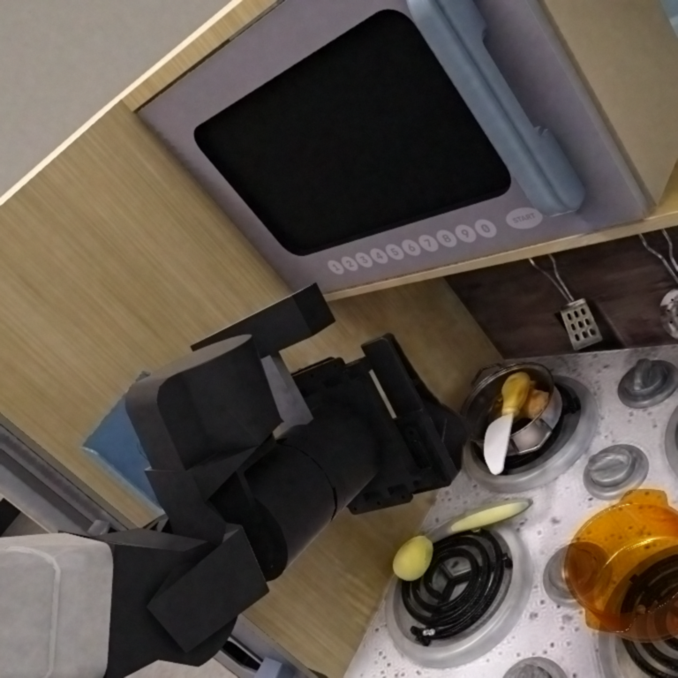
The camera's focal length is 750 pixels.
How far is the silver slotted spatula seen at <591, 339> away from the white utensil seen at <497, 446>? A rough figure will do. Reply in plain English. A straight line from the silver slotted spatula seen at <591, 339> to the white utensil seen at <497, 446> would be 14 centimetres long.
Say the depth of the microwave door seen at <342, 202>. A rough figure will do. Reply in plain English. The microwave door seen at <342, 202> has a depth from the camera of 53 centimetres.
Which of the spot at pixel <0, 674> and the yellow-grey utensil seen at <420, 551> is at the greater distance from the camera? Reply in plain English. In terms of distance to the camera, between the spot at pixel <0, 674> and the yellow-grey utensil seen at <420, 551> the larger belongs to the yellow-grey utensil seen at <420, 551>.
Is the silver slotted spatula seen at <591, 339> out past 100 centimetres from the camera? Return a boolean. False
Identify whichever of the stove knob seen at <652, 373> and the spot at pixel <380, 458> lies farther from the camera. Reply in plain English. Of the two, the stove knob seen at <652, 373> and the spot at pixel <380, 458>, the farther is the stove knob seen at <652, 373>.
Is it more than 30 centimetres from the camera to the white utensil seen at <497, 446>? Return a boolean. True
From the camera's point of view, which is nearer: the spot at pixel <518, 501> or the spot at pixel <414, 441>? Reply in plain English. Comparing the spot at pixel <518, 501> with the spot at pixel <414, 441>, the nearer to the camera is the spot at pixel <414, 441>.
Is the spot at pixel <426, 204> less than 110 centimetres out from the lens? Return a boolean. True
